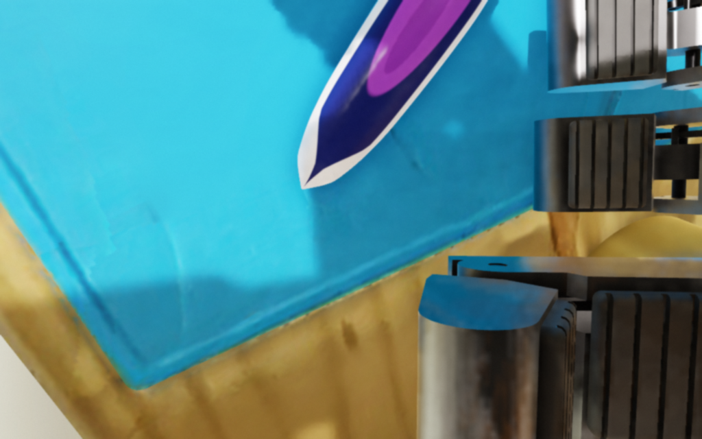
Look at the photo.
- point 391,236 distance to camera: 14.2 cm
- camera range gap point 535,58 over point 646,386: 7.1 cm
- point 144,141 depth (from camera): 10.9 cm
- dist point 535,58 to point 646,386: 9.9 cm
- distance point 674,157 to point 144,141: 12.4 cm
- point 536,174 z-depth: 12.3 cm
